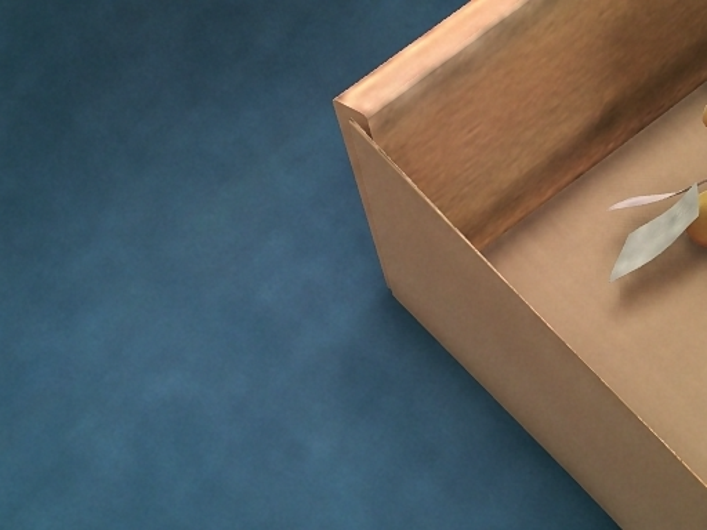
Is the point at (93, 138) out past 120 centimetres from the camera? Write 1 for yes and 0 for no. 0
Camera distance of the point at (511, 211), in centimetres? Number only. 55.8
How much distance separates the camera from the point at (584, 352), in centimetres? Number only. 54.3
Is the distance from the camera to the point at (675, 177) greater than the distance to the point at (515, 4)? Write 1 for yes and 0 for no. 1
Camera distance of the point at (449, 450), in centimetres? Number only. 53.5
What is the direct line distance between the point at (511, 211) and the point at (584, 352), in centimetres? Number only. 5.4
Where along the depth axis is the point at (510, 389), counting from the camera, in centimetres? Number only. 51.5
